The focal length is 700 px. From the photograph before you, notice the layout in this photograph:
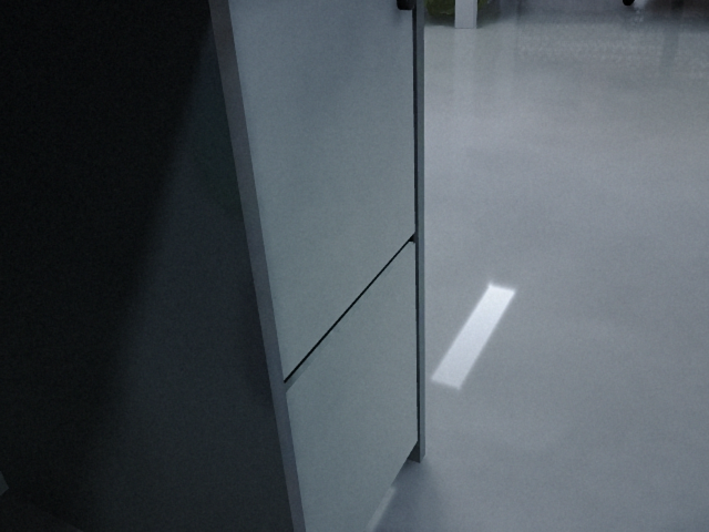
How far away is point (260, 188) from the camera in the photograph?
442 mm

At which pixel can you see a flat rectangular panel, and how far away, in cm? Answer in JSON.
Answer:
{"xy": [368, 431], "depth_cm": 70.1}

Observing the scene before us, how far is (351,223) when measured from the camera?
56.7 centimetres

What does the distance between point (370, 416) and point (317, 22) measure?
391mm

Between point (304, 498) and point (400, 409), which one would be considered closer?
point (304, 498)

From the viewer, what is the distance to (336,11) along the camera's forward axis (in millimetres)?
477

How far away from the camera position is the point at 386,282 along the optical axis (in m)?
0.66

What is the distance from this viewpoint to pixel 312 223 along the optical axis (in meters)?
0.51

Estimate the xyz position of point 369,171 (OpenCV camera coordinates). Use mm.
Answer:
(12, -78, 576)

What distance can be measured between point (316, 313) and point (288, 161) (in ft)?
0.44

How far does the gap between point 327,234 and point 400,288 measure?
0.591 feet

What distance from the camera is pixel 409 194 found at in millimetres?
663

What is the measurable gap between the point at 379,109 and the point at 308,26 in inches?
5.12

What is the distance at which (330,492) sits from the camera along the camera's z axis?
0.65 meters

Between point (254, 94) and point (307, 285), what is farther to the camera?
point (307, 285)

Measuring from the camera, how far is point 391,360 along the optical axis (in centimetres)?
71.6

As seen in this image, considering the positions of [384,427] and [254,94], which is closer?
[254,94]

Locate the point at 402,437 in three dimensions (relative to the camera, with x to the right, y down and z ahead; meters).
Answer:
(0.055, 0.196, 0.802)
